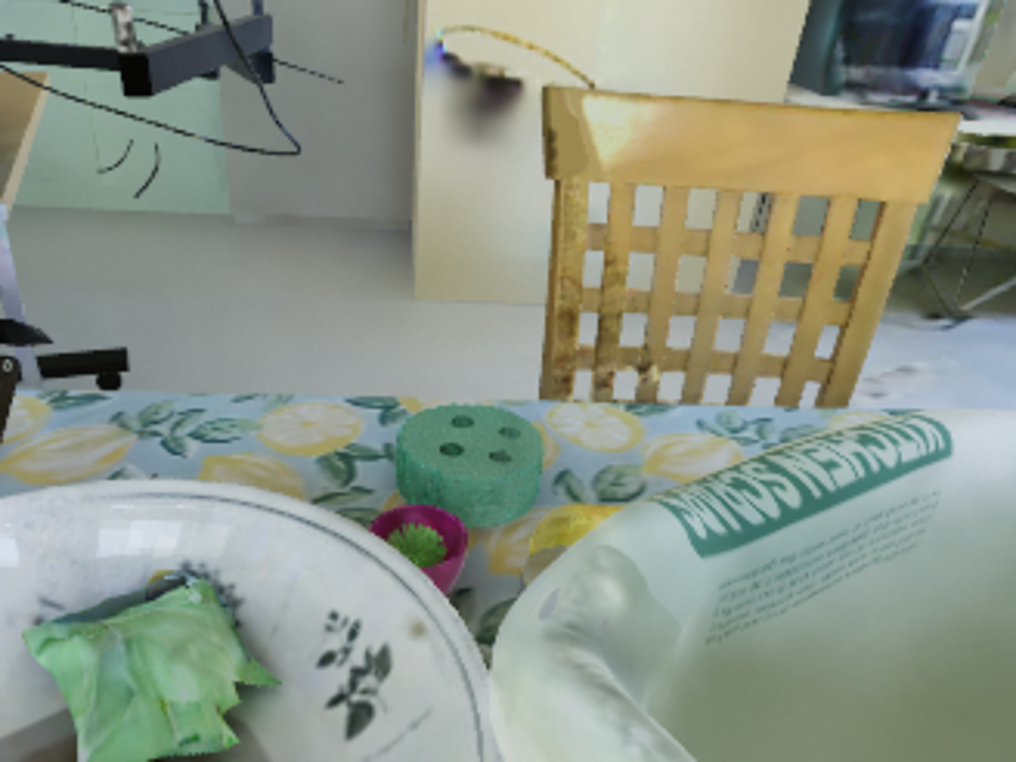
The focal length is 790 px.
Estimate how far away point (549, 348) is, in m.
0.863
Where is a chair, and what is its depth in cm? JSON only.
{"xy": [859, 147], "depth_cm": 81.6}
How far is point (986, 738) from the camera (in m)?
0.293
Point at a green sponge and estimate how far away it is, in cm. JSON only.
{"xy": [463, 447], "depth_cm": 52.5}
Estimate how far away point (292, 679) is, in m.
0.380
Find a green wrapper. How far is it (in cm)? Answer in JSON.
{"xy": [175, 658], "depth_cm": 35.6}
